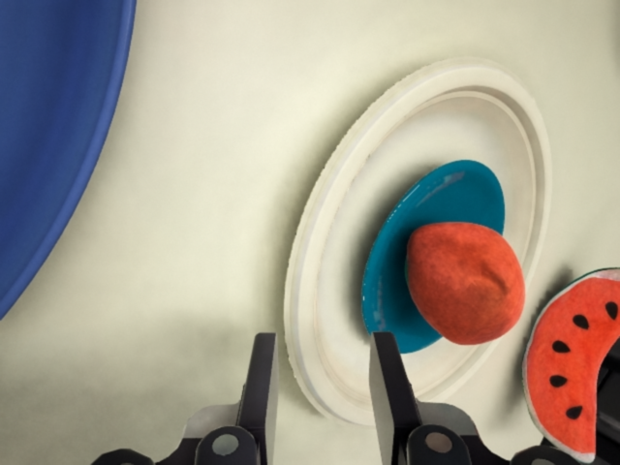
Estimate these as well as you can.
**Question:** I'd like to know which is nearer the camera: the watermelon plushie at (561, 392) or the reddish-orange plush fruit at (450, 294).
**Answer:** reddish-orange plush fruit

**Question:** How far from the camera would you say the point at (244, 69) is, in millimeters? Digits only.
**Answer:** 138

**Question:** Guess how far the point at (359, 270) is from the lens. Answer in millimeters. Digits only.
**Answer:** 193

